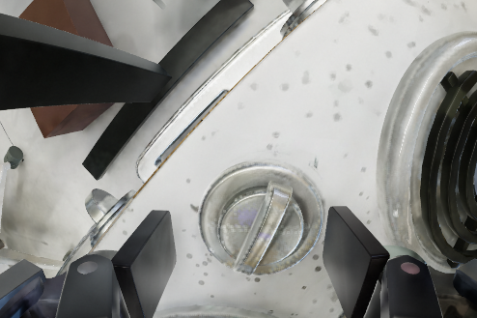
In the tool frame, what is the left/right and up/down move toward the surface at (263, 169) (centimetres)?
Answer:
Right 0.6cm / up 2.3cm.
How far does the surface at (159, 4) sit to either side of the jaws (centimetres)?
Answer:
Left 5.3cm.
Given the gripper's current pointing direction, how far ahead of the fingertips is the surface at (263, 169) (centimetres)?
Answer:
1.1cm.
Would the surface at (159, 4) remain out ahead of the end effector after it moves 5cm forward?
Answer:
Yes.
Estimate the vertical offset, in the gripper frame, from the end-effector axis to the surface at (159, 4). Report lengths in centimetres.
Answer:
Up 11.1cm.
